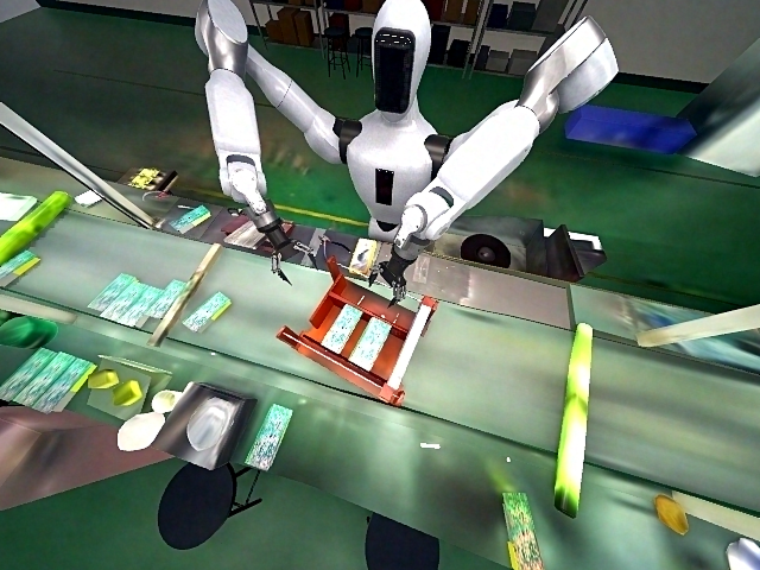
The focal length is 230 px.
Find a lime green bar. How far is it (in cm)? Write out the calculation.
Location: (575, 457)
Endpoints: (564, 515), (585, 324)
Size in pixels = √((585 − 564)² + (515 − 324)²) = 192 px
True size ≈ 59.7 cm
Depth = focal length × true size ÷ size in pixels = 230 × 59.7 ÷ 192 = 71.5 cm
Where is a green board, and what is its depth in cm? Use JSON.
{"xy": [151, 292], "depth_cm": 91.6}
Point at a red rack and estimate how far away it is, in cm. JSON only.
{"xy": [393, 360], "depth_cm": 81.8}
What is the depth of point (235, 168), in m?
0.515
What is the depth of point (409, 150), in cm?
68.5
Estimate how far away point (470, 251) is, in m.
1.197
